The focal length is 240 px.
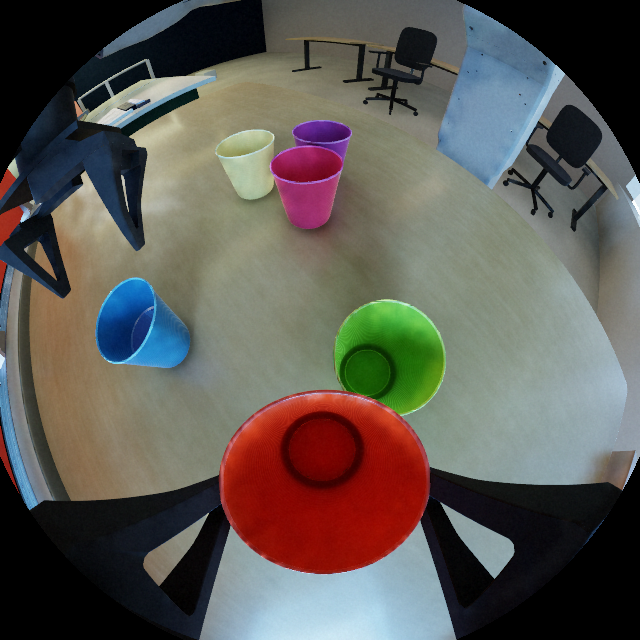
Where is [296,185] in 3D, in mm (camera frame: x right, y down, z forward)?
(-22, -127, 200)

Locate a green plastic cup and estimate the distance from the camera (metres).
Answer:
(392, 363), 0.221 metres

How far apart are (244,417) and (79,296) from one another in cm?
35.1

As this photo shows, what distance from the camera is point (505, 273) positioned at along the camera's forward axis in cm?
26.3

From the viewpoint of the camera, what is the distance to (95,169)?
2.82 inches

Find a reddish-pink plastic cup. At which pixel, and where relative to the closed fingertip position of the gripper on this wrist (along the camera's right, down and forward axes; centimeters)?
(304,205), offset (-1.8, -18.7, 14.9)

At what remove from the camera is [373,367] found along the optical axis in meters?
0.22

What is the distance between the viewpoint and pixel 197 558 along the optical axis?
0.143 feet

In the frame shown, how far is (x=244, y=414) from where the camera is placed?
205mm

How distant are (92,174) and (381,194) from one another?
330mm

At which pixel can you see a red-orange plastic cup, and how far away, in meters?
[314,466], 0.137 meters

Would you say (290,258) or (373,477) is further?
(290,258)

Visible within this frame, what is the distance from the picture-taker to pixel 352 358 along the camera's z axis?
22.3 centimetres

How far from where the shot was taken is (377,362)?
0.22 meters

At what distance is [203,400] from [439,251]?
32.0cm

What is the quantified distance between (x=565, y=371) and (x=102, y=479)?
2.135ft

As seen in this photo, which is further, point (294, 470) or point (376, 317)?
point (376, 317)

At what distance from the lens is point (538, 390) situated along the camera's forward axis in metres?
0.21

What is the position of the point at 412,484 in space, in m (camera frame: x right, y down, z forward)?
(0.037, 0.066, 0.076)

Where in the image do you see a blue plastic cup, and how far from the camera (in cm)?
(130,322), 19.1 cm

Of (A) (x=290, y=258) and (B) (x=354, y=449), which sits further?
(A) (x=290, y=258)

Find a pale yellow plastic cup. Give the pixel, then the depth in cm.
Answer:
(246, 159), 22.3 cm
